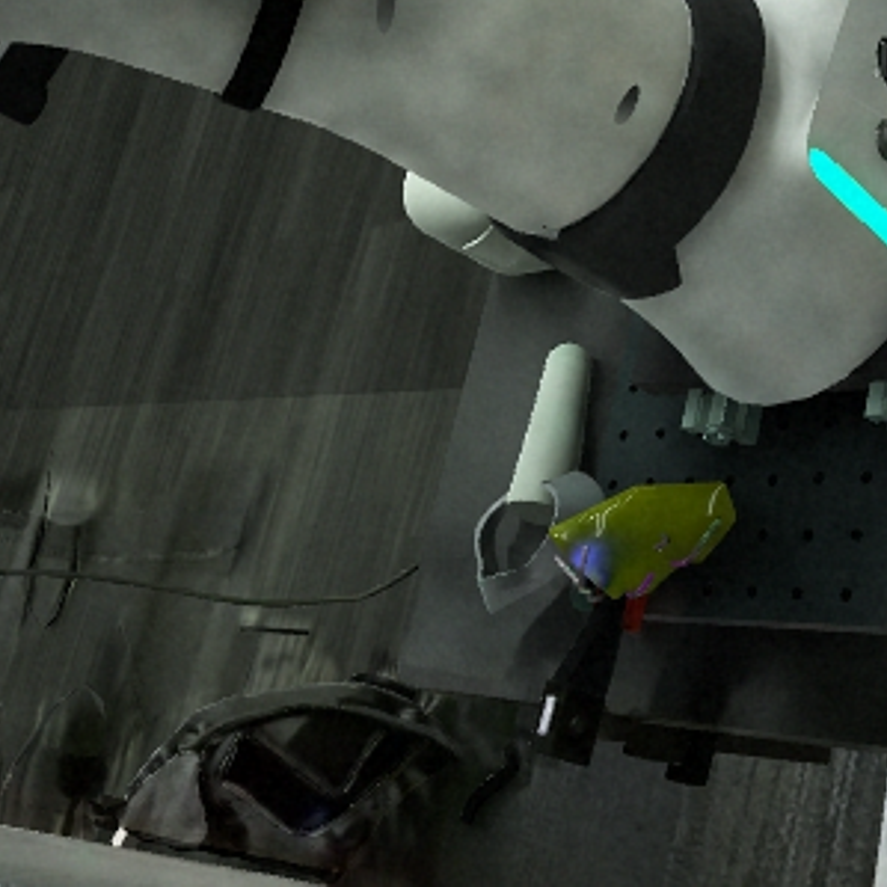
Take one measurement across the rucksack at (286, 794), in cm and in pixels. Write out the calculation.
Real size ≈ 24.2 cm
Endpoints: (271, 866), (310, 685)
Apparent size = √((310 − 271)² + (866 − 685)²) = 185 px
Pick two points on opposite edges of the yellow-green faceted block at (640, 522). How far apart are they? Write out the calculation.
Real size ≈ 4.3 cm
Endpoints: (625, 492), (667, 575)
Apparent size = √((667 − 625)² + (575 − 492)²) = 93 px
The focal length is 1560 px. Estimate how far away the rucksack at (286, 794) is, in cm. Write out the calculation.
Distance from the camera = focal length × real size / apparent size = 1560 × 24.2 / 185 = 204.1 cm
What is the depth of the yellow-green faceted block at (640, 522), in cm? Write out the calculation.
Distance from the camera = focal length × real size / apparent size = 1560 × 4.3 / 93 = 72.1 cm
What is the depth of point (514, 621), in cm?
80.0
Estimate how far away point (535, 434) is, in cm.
79.0
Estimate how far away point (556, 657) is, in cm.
76.8
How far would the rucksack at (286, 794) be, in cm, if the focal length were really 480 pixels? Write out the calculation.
Distance from the camera = focal length × real size / apparent size = 480 × 24.2 / 185 = 62.8 cm
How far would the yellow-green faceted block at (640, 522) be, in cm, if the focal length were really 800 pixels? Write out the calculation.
Distance from the camera = focal length × real size / apparent size = 800 × 4.3 / 93 = 37.0 cm
